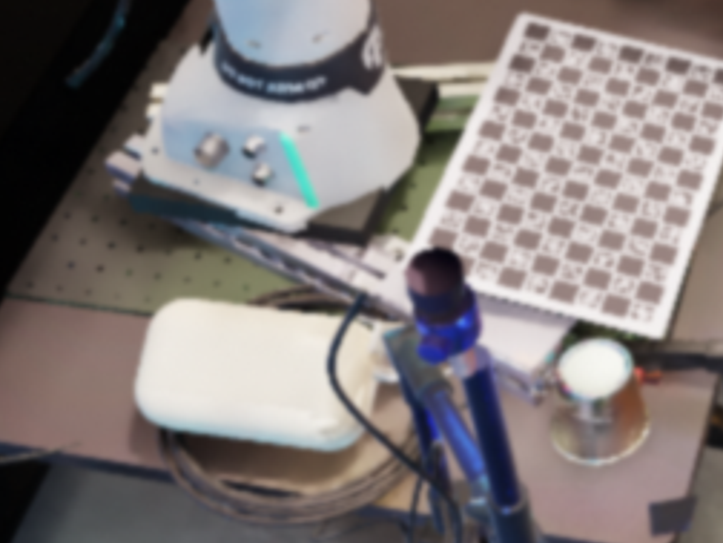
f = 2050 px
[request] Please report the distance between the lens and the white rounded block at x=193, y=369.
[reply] 148 centimetres from the camera.
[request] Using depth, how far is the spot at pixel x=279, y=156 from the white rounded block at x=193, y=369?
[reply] Around 19 centimetres, point to point.
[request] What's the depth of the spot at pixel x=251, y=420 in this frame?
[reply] It's 146 centimetres away.
